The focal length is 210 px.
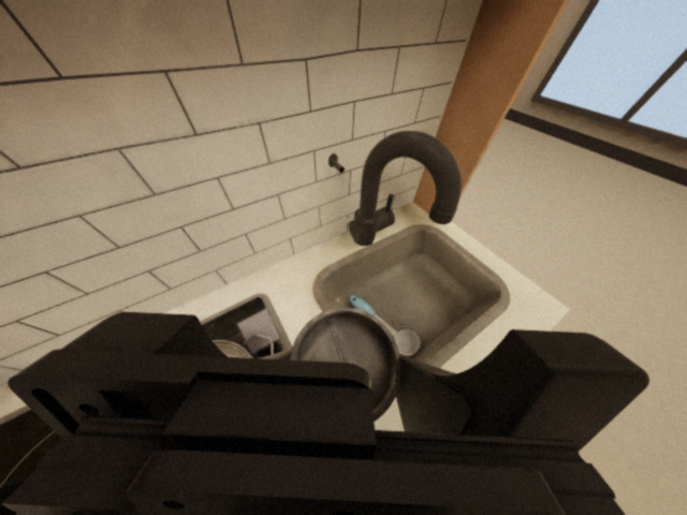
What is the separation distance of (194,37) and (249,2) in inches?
1.61

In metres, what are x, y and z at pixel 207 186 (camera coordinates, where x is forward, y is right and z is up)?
(0.194, -0.124, 0.065)

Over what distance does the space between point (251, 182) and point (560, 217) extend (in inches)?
79.01

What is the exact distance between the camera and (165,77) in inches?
5.39

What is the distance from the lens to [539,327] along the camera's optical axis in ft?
0.879

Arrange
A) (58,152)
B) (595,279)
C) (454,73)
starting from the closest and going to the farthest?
(58,152) → (454,73) → (595,279)

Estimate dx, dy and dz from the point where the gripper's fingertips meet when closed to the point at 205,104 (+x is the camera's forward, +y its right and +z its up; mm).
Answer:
(5, -101, 180)

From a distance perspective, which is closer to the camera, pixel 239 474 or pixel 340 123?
pixel 239 474

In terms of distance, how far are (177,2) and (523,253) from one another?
160.2cm

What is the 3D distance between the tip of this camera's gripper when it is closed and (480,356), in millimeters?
189

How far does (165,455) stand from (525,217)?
1.909 metres

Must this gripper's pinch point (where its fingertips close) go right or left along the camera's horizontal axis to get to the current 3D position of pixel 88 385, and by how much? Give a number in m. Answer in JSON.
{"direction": "left", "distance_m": 0.041}

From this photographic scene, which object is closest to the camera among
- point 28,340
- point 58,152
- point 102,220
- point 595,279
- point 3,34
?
point 3,34

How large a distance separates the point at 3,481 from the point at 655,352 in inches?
70.66

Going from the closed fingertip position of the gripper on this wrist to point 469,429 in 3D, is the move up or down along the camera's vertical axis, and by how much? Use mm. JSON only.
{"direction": "up", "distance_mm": 18}

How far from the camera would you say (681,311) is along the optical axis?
1039 mm

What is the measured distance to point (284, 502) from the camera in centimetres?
2.4

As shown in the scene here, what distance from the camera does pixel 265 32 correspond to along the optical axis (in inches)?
5.82

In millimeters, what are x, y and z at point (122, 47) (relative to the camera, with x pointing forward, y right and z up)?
(121, -125, 119)

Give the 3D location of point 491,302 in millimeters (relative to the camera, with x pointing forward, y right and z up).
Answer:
(301, 208, -63)

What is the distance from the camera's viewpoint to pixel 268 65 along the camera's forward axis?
0.161 meters

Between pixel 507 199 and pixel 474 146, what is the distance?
166.1cm

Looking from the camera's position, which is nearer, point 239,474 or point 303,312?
point 239,474

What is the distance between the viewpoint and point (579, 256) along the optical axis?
1.236 meters

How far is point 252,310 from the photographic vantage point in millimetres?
267

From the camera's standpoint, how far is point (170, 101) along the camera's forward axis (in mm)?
145

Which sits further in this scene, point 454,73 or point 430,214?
point 454,73
